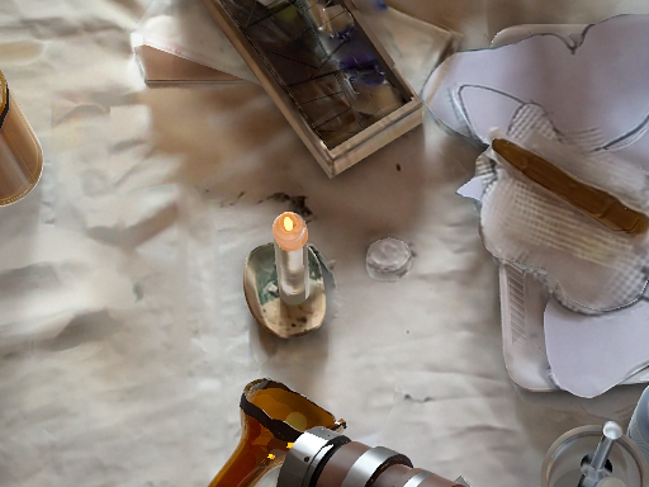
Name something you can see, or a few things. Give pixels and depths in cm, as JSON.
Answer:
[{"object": "small round cap", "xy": [396, 255], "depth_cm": 143.0}, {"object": "white candle", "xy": [288, 273], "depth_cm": 134.5}, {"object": "brown strip", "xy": [578, 192], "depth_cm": 141.4}]

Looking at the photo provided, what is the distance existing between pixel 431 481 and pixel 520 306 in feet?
1.355

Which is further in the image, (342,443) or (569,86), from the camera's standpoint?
(569,86)

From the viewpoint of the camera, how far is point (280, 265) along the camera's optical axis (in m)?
1.336

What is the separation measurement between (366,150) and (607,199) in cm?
18.9

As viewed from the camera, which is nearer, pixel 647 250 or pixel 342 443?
pixel 342 443

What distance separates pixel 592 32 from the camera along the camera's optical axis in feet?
4.792

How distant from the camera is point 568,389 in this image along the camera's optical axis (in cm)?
137.2

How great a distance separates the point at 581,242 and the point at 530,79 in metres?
0.139

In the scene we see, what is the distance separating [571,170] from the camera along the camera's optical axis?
4.670 feet

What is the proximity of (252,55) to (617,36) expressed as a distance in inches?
11.24

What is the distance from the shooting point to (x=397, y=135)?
1.459 metres

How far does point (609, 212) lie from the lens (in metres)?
1.408

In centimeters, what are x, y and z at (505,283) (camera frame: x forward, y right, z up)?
(140.2, 13.6, -3.0)

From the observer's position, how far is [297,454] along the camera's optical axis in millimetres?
1042

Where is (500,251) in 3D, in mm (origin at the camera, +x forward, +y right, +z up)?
(1406, 132, -6)

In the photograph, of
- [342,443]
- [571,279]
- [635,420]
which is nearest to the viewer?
[342,443]

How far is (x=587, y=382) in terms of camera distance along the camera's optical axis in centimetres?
137.2
